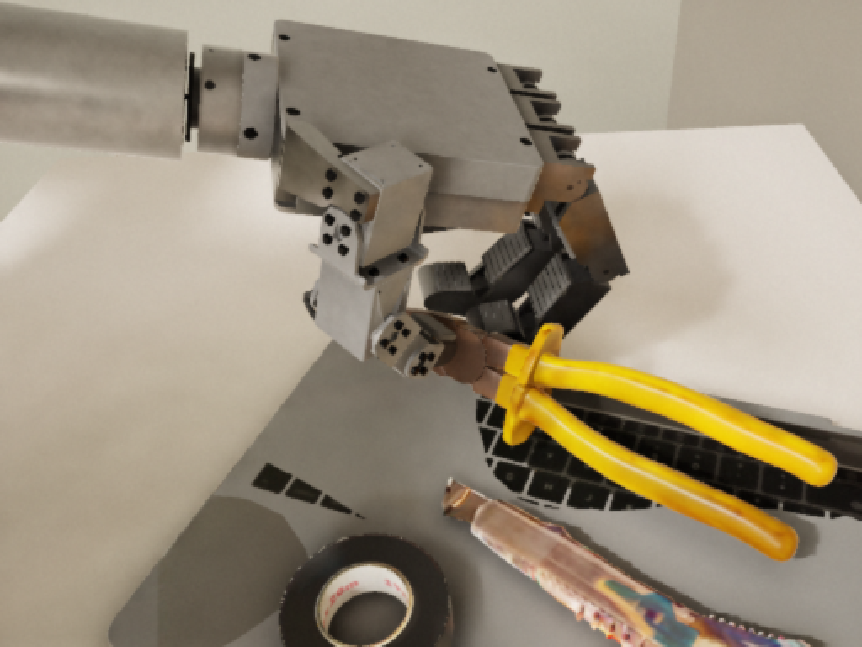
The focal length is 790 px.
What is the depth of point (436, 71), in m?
0.345
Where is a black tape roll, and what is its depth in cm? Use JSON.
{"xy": [386, 561], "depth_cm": 32.3}
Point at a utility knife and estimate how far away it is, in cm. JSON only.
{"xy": [620, 604], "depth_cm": 30.5}
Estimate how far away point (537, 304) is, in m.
0.383
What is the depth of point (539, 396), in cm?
35.5
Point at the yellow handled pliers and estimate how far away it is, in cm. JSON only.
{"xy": [507, 366], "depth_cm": 36.2}
